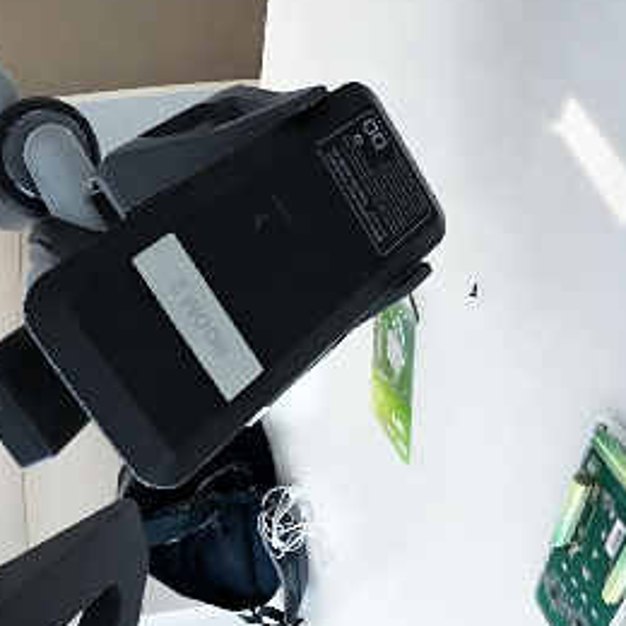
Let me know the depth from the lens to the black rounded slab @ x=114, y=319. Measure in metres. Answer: Estimated at 0.157 m.
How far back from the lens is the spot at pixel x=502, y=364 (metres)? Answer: The spot at pixel x=502, y=364 sits about 0.351 m away.
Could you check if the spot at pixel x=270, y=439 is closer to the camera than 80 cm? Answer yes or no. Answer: no
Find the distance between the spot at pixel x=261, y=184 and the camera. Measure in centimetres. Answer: About 18.4 cm from the camera.
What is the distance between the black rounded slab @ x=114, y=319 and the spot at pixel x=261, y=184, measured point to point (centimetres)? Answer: ~5.4 cm
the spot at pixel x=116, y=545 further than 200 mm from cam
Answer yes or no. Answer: no
